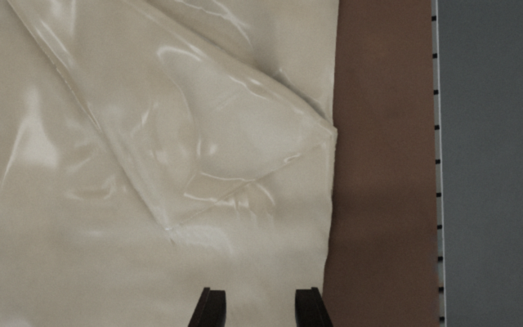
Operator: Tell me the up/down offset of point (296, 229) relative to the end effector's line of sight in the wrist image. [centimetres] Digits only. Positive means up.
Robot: 1.1
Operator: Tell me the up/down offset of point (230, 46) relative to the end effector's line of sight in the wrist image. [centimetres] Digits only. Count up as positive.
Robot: 21.4
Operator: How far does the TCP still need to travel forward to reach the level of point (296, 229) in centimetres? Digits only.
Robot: 10.6
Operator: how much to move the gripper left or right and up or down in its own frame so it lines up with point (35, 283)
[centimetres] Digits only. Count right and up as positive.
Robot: [-26.7, -5.6]
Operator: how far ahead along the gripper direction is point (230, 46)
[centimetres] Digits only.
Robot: 11.1
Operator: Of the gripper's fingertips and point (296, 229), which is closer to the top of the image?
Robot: point (296, 229)
